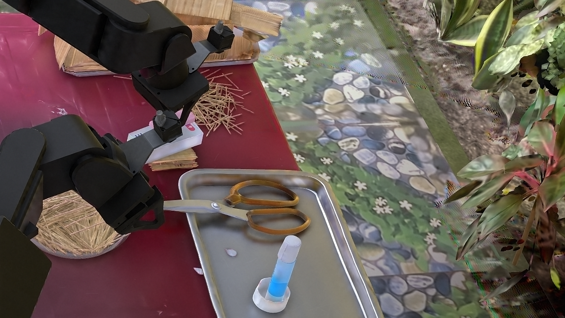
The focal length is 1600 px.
camera depth of the stick panel at x=152, y=167 ... 2.16 metres
more distant of the orange handled scissors at x=177, y=206 / the surface at x=122, y=173 ... the orange handled scissors at x=177, y=206
range offset the surface at x=197, y=268 behind the surface at x=14, y=151 ... 0.33 metres
